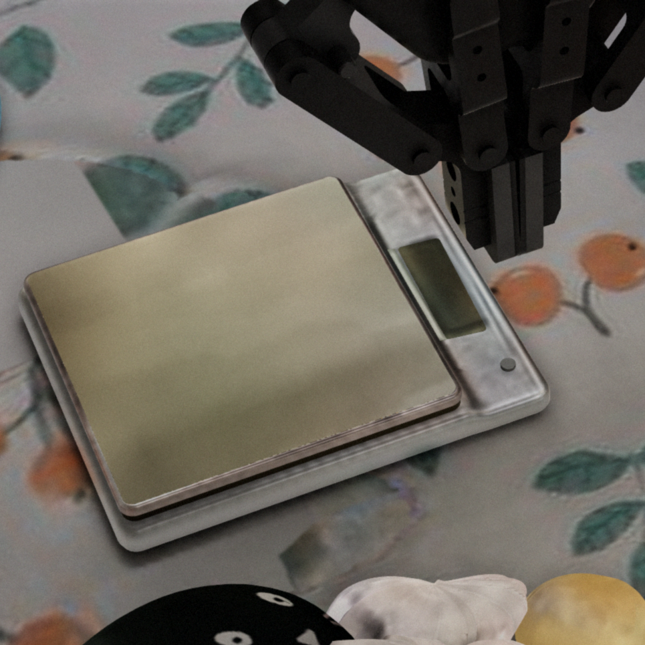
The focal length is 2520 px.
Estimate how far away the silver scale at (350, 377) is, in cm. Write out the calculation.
Physical size: about 12.9 cm
Edges: (66, 419), (481, 274)
Size in the image = sqrt((481 - 66)^2 + (419 - 274)^2) = 440 px
Distance from the camera = focal length * physical size / size in the image = 2520 * 12.9 / 440 = 73.9 cm
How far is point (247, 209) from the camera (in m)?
0.749
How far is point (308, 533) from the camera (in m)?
0.688
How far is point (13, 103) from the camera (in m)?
0.812
